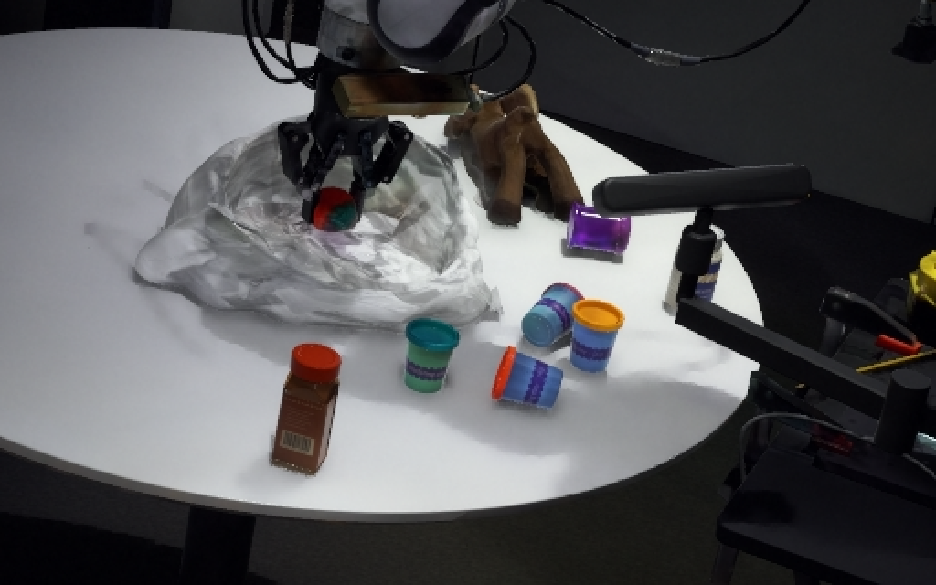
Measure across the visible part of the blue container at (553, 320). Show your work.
Actual span ≈ 6.6 cm
Edges: (530, 342), (575, 292)
Span in the image = √((575 − 530)² + (342 − 292)²) = 67 px
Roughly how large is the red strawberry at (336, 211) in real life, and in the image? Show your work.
Actual span ≈ 4.3 cm
Edges: (336, 188), (336, 232)
Span in the image = 232 − 188 = 44 px
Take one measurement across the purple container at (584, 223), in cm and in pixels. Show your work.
Actual span ≈ 5.3 cm
Edges: (568, 223), (619, 232)
Span in the image = √((619 − 568)² + (232 − 223)²) = 52 px
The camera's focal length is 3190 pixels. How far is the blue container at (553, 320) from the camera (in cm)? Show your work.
Distance = focal length × actual span / span in the image = 3190 × 6.6 / 67 = 314.2 cm
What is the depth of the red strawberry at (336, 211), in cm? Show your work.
Distance = focal length × actual span / span in the image = 3190 × 4.3 / 44 = 311.8 cm
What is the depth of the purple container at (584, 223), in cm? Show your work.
Distance = focal length × actual span / span in the image = 3190 × 5.3 / 52 = 325.1 cm
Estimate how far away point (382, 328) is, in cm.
302.8
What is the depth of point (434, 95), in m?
3.04
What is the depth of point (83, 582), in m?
3.90
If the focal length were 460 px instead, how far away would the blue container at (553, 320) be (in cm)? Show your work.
Distance = focal length × actual span / span in the image = 460 × 6.6 / 67 = 45.3 cm
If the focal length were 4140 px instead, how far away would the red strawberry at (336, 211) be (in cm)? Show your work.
Distance = focal length × actual span / span in the image = 4140 × 4.3 / 44 = 404.6 cm
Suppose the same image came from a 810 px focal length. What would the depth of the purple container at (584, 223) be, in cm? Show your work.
Distance = focal length × actual span / span in the image = 810 × 5.3 / 52 = 82.6 cm
